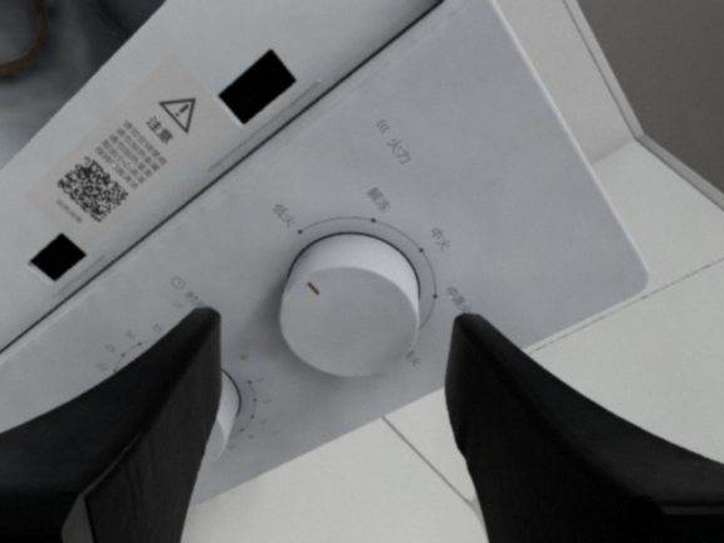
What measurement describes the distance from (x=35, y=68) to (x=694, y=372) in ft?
2.174

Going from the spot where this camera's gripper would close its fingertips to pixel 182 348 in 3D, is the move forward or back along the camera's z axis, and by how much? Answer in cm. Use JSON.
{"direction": "back", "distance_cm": 2.9}

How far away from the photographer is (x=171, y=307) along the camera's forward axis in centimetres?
16.3

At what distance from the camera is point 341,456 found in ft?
1.441

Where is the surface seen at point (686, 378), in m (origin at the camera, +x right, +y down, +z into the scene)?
(0.358, 0.118, 0.589)

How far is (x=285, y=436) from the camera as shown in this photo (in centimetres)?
19.1

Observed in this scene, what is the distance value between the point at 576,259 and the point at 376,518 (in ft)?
1.175

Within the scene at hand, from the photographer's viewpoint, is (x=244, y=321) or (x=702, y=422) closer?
(x=244, y=321)

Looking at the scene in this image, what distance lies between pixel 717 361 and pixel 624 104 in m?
0.573

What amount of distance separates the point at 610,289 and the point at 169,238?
4.90 inches

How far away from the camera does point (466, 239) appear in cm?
14.4

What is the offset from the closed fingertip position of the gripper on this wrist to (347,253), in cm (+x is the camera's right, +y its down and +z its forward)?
(0.2, -2.2, 1.1)

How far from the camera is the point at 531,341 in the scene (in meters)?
0.161

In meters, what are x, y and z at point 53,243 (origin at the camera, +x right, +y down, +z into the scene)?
(-0.116, -0.011, 0.200)

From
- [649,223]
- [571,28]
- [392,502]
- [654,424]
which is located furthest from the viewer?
[571,28]

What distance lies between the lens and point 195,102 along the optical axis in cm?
16.3

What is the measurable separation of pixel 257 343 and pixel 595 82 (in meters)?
0.985

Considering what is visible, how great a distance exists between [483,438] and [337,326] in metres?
0.051

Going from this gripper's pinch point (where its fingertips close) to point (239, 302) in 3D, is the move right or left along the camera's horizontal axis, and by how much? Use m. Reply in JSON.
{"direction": "left", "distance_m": 0.031}

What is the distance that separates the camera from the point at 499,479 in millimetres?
97

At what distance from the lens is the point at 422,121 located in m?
0.128

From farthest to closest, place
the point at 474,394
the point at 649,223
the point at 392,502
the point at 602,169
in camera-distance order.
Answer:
1. the point at 602,169
2. the point at 649,223
3. the point at 392,502
4. the point at 474,394

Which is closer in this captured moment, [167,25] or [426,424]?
[167,25]

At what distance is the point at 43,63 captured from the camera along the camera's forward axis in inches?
12.47

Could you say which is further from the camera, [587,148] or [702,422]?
[587,148]

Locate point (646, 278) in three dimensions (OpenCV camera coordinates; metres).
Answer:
(0.078, 0.002, 0.147)

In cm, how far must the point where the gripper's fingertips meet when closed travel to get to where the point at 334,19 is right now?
9.0
